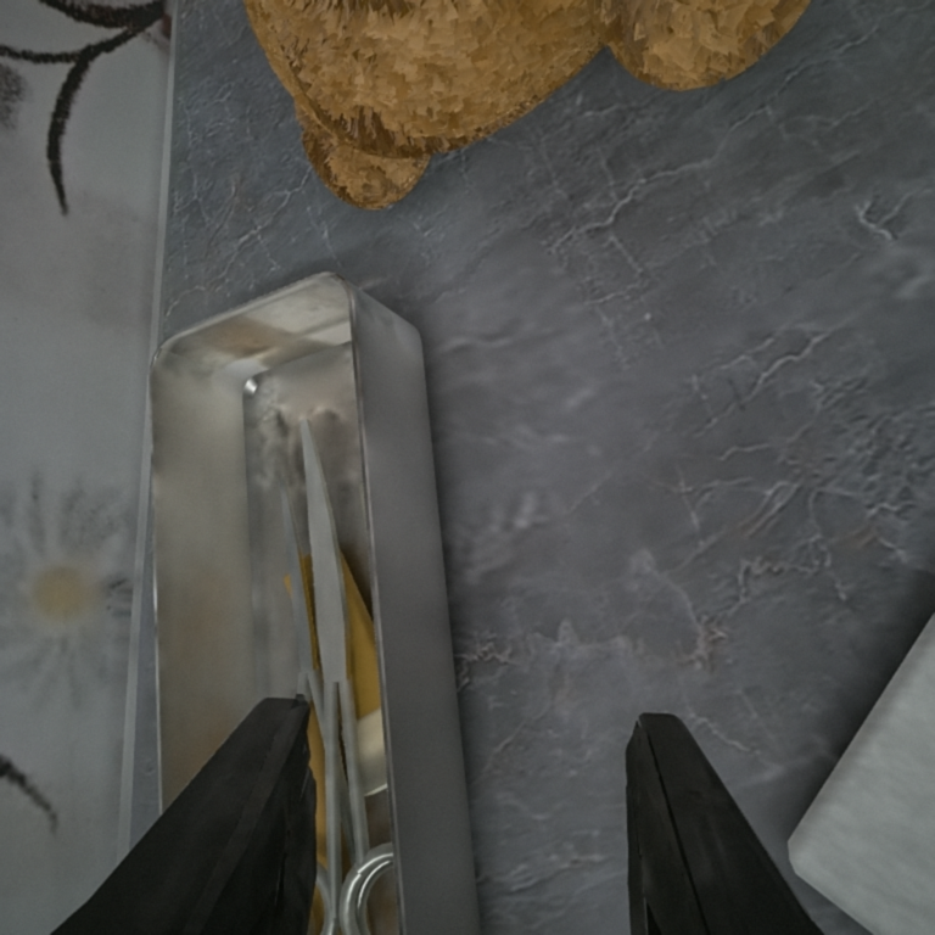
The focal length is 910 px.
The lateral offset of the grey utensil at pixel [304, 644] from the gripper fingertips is 4.6 cm left.
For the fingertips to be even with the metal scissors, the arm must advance 9.7 cm.
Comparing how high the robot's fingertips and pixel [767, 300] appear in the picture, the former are lower.
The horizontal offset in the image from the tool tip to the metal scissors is 3.8 cm left.
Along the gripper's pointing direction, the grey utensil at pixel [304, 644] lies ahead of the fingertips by 9.7 cm.
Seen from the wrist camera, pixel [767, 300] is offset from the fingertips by 6.1 cm right.
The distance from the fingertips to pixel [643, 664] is 10.4 cm.
